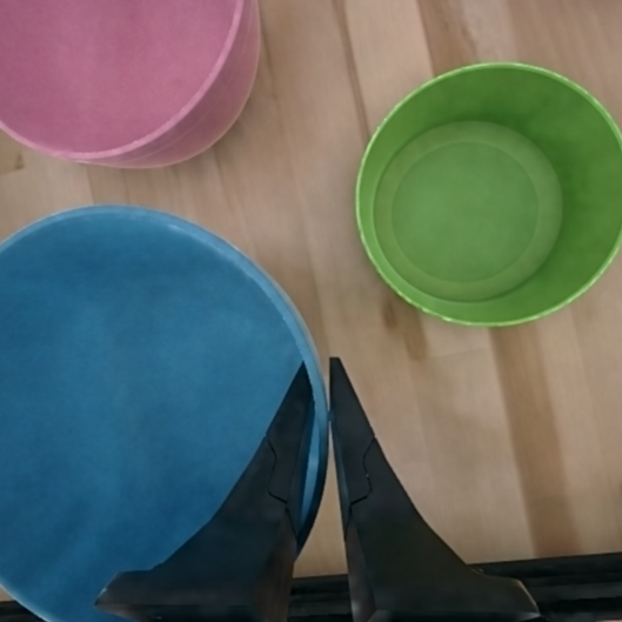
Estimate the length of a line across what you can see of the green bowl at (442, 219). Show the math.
True span ≈ 11.9 cm
Edges: (495, 62), (495, 325)
Span in pixels = 325 - 62 = 263 px
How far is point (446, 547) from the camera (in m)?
0.067
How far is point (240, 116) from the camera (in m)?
0.215
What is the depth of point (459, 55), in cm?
19.5
